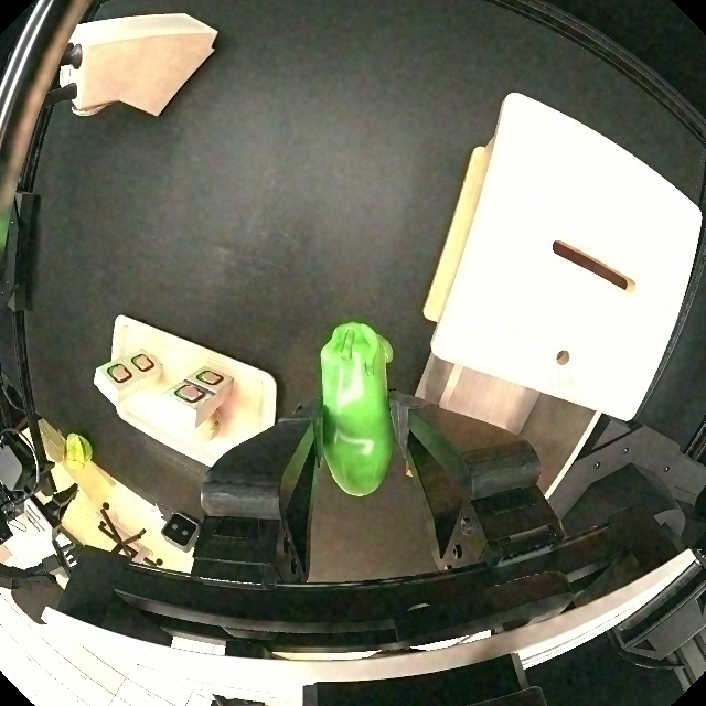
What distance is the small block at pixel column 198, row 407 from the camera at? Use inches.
The small block at pixel column 198, row 407 has a depth from the camera of 9.7 inches.

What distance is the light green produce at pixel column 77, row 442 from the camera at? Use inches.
The light green produce at pixel column 77, row 442 has a depth from the camera of 14.8 inches.

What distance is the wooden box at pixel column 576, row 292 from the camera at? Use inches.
The wooden box at pixel column 576, row 292 has a depth from the camera of 5.5 inches.

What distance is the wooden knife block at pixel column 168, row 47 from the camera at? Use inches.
The wooden knife block at pixel column 168, row 47 has a depth from the camera of 6.5 inches.

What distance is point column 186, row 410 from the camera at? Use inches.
Point column 186, row 410 has a depth from the camera of 9.6 inches.

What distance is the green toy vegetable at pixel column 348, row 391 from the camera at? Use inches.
The green toy vegetable at pixel column 348, row 391 has a depth from the camera of 5.2 inches.

